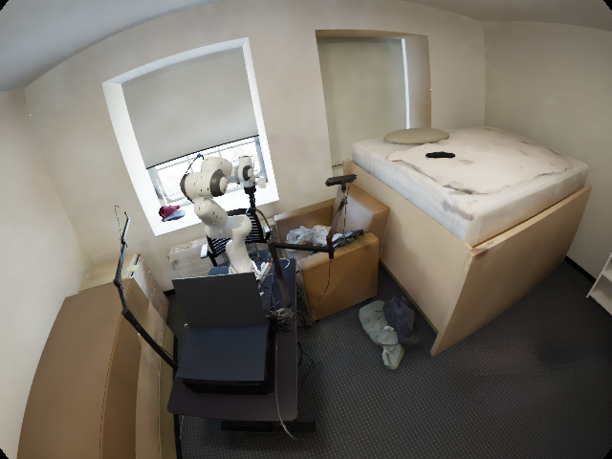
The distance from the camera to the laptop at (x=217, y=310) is 1.06 meters.
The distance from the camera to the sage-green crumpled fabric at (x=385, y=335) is 1.70 meters.
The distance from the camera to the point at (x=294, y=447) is 1.18 meters.
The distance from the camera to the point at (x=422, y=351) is 1.61 meters.
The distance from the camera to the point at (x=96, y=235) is 1.89 meters.
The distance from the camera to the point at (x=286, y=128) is 2.03 meters.
